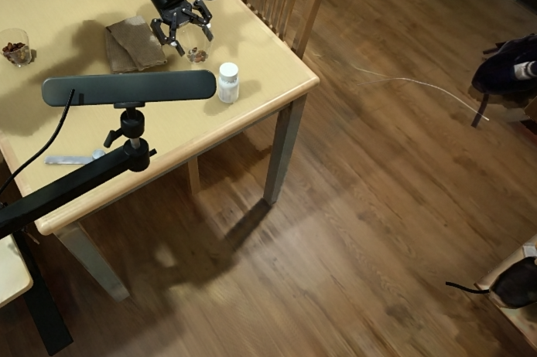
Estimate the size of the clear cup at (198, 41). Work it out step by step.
True size ~ 9.4 cm
Edge pixels: (190, 24), (207, 60)
Size in the image = sqrt((207 - 190)**2 + (60 - 24)**2) = 40 px
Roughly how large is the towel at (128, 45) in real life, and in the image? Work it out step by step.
True size ~ 13.3 cm
Edge pixels: (106, 52), (155, 38)
Size in the image = sqrt((155 - 106)**2 + (52 - 38)**2) = 51 px
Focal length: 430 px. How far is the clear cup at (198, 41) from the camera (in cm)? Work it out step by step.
Depth = focal length * true size / size in the image = 430 * 9.4 / 40 = 101.0 cm
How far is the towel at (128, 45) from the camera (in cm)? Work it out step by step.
Depth = focal length * true size / size in the image = 430 * 13.3 / 51 = 112.1 cm
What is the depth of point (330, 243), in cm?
170.0
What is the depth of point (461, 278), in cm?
164.2
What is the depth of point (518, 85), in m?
2.018
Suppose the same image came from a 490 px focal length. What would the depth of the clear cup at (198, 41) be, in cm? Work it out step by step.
Depth = focal length * true size / size in the image = 490 * 9.4 / 40 = 115.2 cm
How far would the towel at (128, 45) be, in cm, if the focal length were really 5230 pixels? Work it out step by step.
Depth = focal length * true size / size in the image = 5230 * 13.3 / 51 = 1363.9 cm
